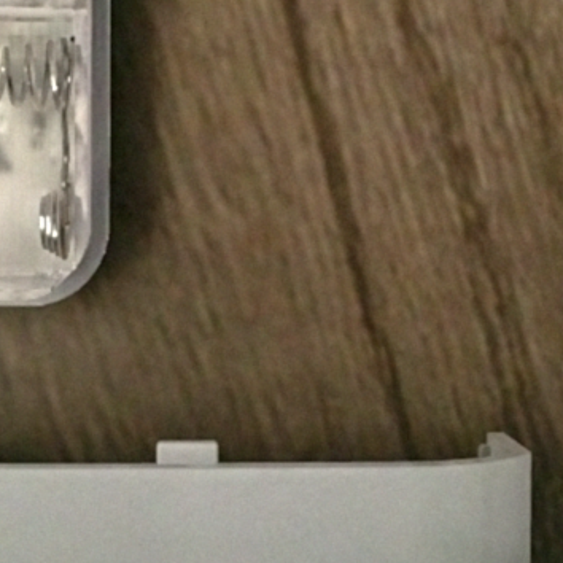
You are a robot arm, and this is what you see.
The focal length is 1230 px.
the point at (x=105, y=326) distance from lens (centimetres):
11.7
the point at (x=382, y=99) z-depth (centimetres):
11.7
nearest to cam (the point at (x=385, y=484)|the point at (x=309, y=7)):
point at (x=385, y=484)
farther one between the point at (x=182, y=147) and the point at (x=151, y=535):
point at (x=182, y=147)
